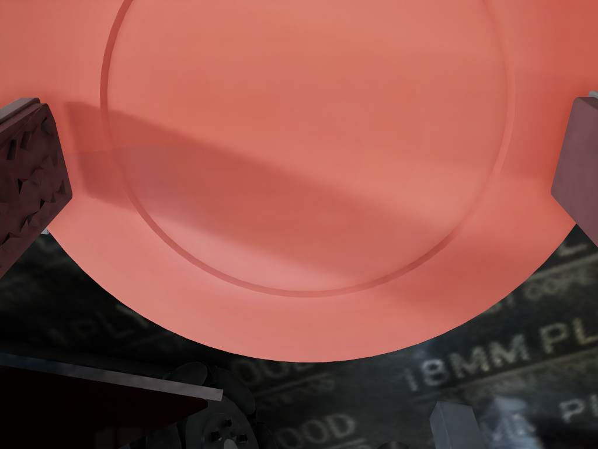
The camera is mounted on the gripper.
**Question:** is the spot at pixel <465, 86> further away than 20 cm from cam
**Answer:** no

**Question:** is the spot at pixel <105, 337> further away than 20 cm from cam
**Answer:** yes

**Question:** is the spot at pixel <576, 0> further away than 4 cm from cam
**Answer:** yes

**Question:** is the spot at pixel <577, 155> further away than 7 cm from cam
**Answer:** yes

